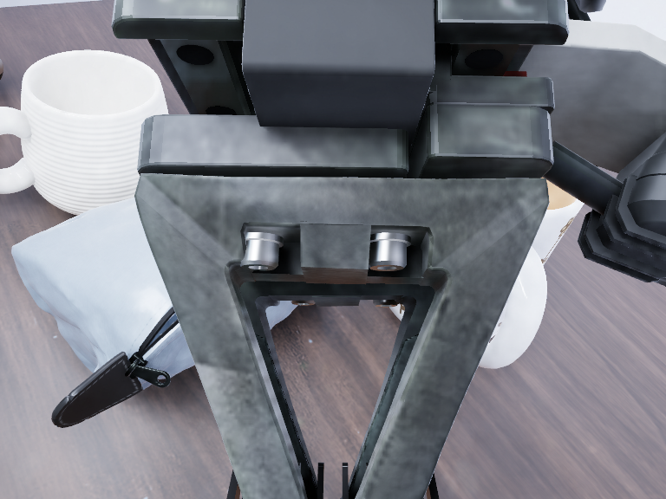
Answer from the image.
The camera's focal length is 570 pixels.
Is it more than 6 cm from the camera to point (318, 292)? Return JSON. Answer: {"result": true}
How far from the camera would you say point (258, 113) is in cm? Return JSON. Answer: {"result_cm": 8.8}
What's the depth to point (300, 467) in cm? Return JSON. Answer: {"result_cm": 11.9}
